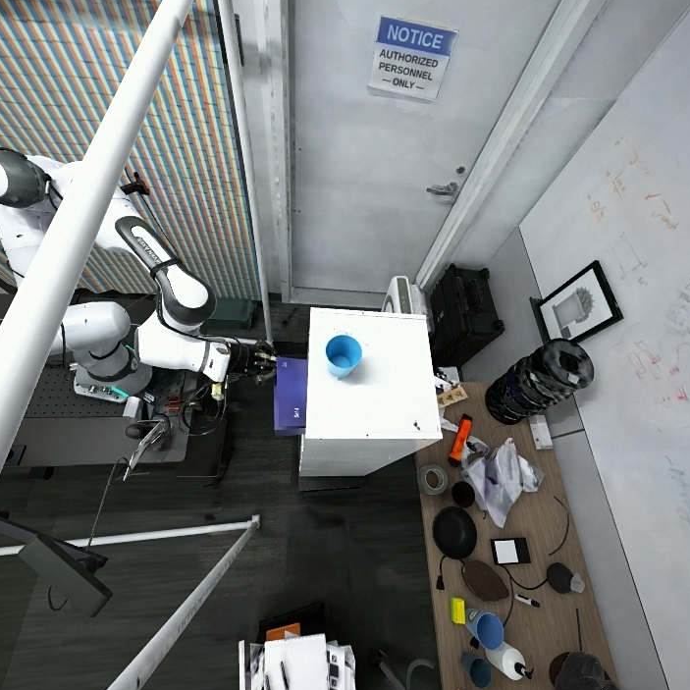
**Question:** which of the spot at pixel 138,664 and the spot at pixel 528,16 does the camera see from farther away
**Answer:** The spot at pixel 528,16.

**Question:** Estimate depth: the plastic bag located at 499,489. No need to be exact.
**Answer:** Approx. 128 cm.

**Question:** depth from camera for the white shelf cabinet located at 346,413
No need to be exact.
**Answer:** Approx. 72 cm.

